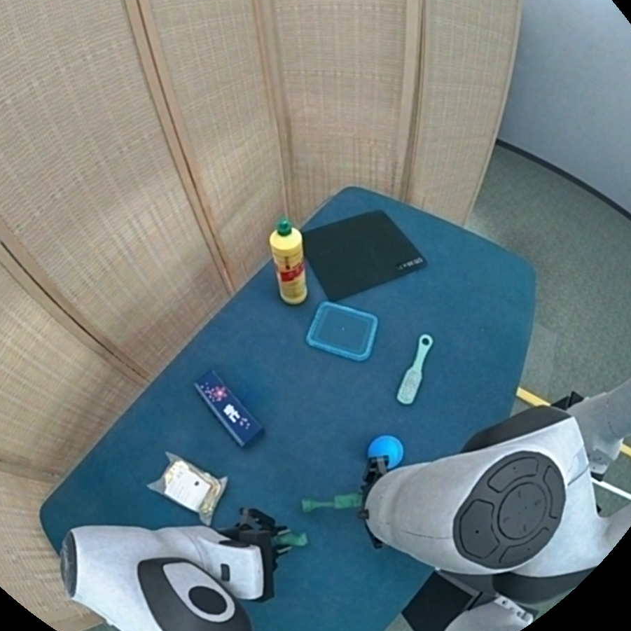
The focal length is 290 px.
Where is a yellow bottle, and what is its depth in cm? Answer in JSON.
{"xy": [285, 248], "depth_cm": 54.0}
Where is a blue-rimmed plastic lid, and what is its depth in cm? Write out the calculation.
Position in the image: (332, 320)
Edge pixels: (313, 321), (373, 340)
Size in pixels = √((373 - 313)² + (340 - 321)²) = 63 px
Actual size ≈ 13.8 cm
Depth = focal length × actual size / size in pixels = 290 × 13.8 / 63 = 63.5 cm
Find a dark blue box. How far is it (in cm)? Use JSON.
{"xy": [223, 398], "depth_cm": 51.7}
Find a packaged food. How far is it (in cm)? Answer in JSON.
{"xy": [206, 495], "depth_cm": 38.3}
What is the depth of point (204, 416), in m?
0.529
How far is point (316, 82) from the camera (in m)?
0.861
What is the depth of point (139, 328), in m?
0.823
